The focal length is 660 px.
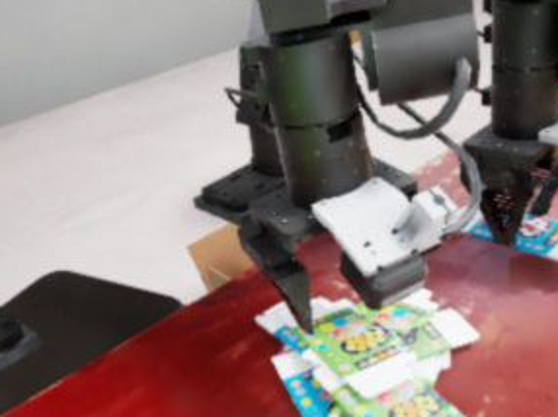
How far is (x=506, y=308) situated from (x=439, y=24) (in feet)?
0.892

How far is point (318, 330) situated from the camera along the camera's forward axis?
1.696 feet

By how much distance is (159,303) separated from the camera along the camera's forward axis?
3.394 feet

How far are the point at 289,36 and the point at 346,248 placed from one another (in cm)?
12.5

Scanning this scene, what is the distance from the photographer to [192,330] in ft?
1.863

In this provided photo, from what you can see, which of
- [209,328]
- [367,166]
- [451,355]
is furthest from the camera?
[209,328]

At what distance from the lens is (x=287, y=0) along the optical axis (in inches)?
13.96

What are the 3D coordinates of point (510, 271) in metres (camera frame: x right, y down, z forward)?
(0.213, 0.058, 0.587)

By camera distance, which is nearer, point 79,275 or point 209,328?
point 209,328

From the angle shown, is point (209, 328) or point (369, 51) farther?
point (209, 328)

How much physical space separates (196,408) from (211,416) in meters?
0.016

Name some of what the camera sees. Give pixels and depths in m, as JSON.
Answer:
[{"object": "flat green box", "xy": [350, 357], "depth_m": 0.480}]

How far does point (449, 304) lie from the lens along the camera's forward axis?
556 mm

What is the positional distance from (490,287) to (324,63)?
29.1 centimetres

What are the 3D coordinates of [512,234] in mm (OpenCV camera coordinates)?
(203, 23, 558)

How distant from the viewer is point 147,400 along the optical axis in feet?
1.638

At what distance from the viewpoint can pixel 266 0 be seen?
355 mm

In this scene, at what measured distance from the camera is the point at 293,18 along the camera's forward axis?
0.359 metres
